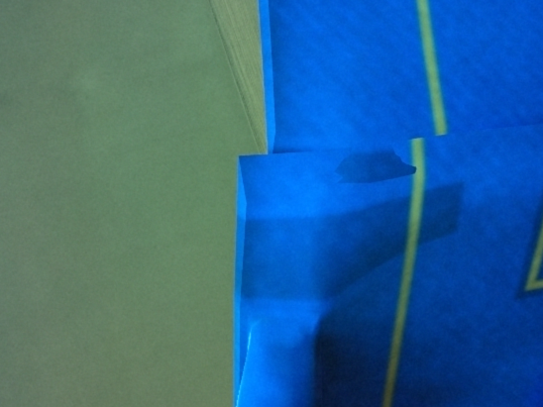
Taking depth into account, what's the distance between point (306, 247) and point (503, 296) (millimetres)?
Taking depth into account, point (306, 247) and point (503, 296) are 56 mm apart.
What's the distance from my viewpoint to point (148, 234) (millimetres)?
The camera depth at point (148, 234) is 470 mm.
does point (57, 343) sit closer to the lens than point (306, 138) does
Yes or no?
No
Is point (503, 296) more distant from the camera than 300 mm? Yes or no?
No
What's the depth to point (306, 247) (millimetres)?
The camera depth at point (306, 247) is 86 mm.
